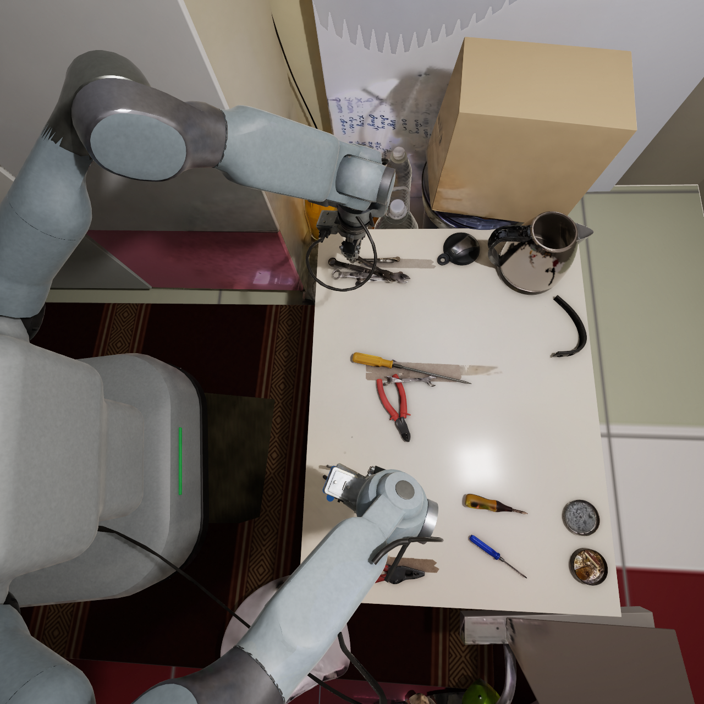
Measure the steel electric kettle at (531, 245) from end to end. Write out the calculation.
Physical size ≈ 17.7 cm
Opposite edges: (502, 226), (568, 270)
Size in pixels = √((568 − 502)² + (270 − 226)²) = 79 px
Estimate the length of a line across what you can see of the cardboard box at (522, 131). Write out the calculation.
Physical size ≈ 38.5 cm
Opposite edges: (435, 124), (628, 141)
Size in pixels = √((628 − 435)² + (141 − 124)²) = 194 px
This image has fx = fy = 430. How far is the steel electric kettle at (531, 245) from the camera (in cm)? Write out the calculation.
Depth = focal length × physical size / size in pixels = 430 × 17.7 / 79 = 96.3 cm
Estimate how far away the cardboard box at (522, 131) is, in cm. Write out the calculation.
Depth = focal length × physical size / size in pixels = 430 × 38.5 / 194 = 85.3 cm
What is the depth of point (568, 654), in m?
0.856
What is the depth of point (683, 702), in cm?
82.2
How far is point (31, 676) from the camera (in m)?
0.408
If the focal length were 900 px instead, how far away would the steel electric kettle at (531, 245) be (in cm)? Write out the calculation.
Depth = focal length × physical size / size in pixels = 900 × 17.7 / 79 = 201.6 cm
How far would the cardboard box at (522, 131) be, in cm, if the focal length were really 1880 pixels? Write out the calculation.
Depth = focal length × physical size / size in pixels = 1880 × 38.5 / 194 = 373.1 cm
